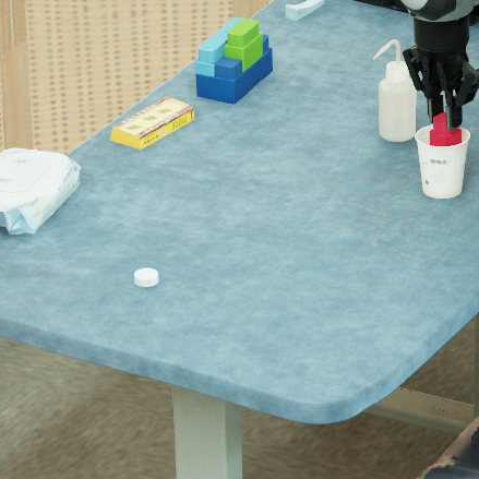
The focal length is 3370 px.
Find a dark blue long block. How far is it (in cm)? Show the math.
Position in the image: (238, 82)
Endpoints: (226, 56), (248, 91)
Size in the image = sqrt((248 - 226)**2 + (91 - 56)**2) = 41 px
Actual size ~ 6.4 cm
Distance = focal length * actual size / size in the image = 3370 * 6.4 / 41 = 526.0 cm
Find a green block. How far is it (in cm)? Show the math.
Position in the image: (251, 43)
Endpoints: (243, 18), (243, 71)
Size in the image = 71 - 18 = 53 px
Actual size ~ 8.3 cm
Distance = focal length * actual size / size in the image = 3370 * 8.3 / 53 = 527.8 cm
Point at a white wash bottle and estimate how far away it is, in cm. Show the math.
Position in the image: (392, 107)
Endpoints: (397, 84), (397, 141)
Size in the image = 141 - 84 = 57 px
Actual size ~ 8.5 cm
Distance = focal length * actual size / size in the image = 3370 * 8.5 / 57 = 502.5 cm
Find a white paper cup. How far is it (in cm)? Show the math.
Position in the image: (436, 176)
Endpoints: (419, 160), (464, 163)
Size in the image = sqrt((464 - 419)**2 + (163 - 160)**2) = 45 px
Actual size ~ 6.3 cm
Distance = focal length * actual size / size in the image = 3370 * 6.3 / 45 = 471.8 cm
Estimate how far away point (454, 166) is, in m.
4.634
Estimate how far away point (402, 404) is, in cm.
566.2
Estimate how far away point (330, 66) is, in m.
5.049
